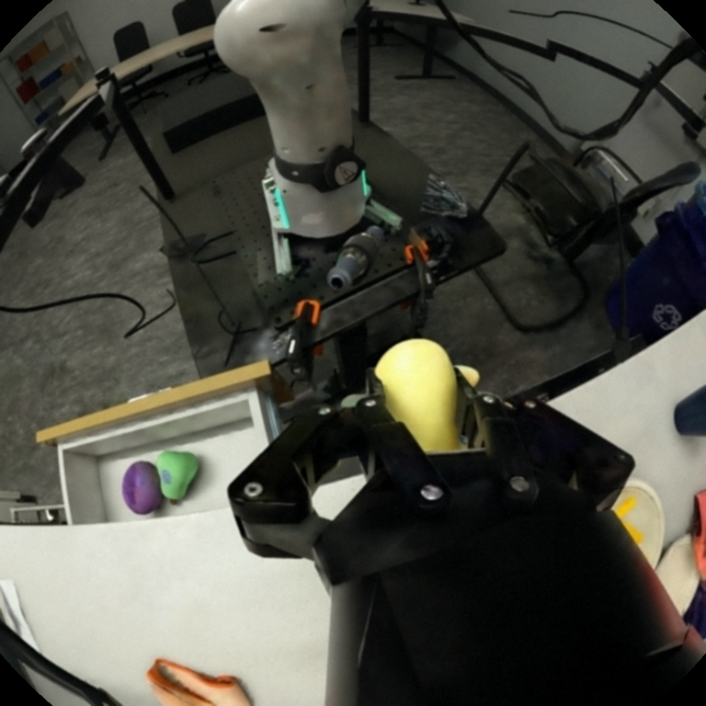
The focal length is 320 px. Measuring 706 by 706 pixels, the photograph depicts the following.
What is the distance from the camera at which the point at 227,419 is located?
45.2 cm

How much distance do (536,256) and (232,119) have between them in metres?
1.502

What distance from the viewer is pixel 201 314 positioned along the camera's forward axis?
0.512 m

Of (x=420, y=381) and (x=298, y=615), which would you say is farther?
(x=298, y=615)

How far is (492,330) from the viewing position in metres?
1.287

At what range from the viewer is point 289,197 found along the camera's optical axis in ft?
1.402

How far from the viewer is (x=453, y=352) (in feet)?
4.125

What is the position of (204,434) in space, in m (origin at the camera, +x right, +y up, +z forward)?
(-0.238, -0.130, 0.463)

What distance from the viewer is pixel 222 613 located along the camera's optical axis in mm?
237

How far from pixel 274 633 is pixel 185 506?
0.888 feet

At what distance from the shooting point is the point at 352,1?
0.625 feet

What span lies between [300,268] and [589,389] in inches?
18.02

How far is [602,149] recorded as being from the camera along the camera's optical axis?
886 mm

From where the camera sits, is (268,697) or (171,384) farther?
(171,384)

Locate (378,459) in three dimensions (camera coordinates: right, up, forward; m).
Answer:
(0.009, -0.036, 0.104)

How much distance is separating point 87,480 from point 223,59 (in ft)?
2.090

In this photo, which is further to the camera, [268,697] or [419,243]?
[419,243]
